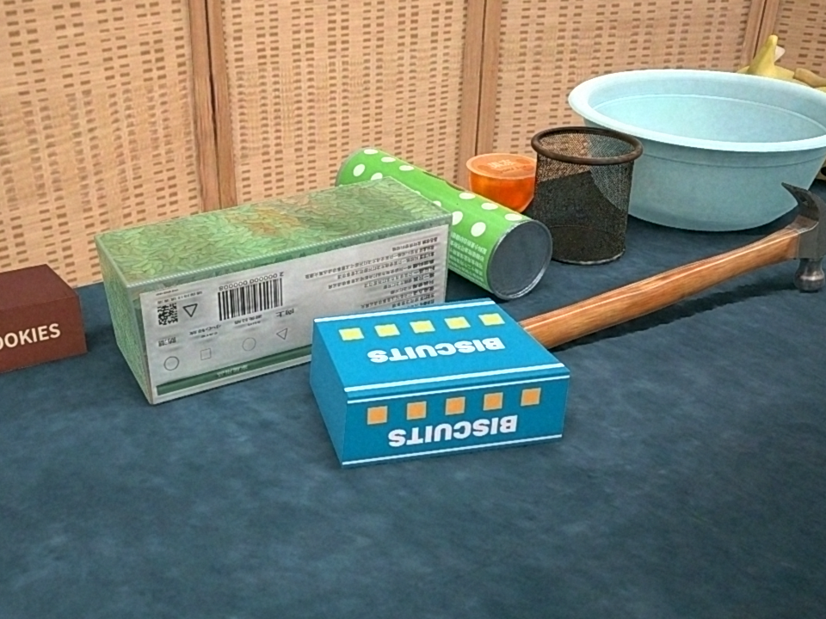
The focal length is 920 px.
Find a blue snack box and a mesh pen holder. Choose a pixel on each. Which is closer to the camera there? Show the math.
Blue snack box: at (434, 357), depth ≈ 58.6 cm
Mesh pen holder: at (569, 247), depth ≈ 81.9 cm
Depths: 58.6 < 81.9
Closer: blue snack box
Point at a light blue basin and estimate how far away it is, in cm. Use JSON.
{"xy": [690, 126], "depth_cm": 102.1}
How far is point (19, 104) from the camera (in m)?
1.138
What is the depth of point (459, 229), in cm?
76.4
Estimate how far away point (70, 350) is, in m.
0.692
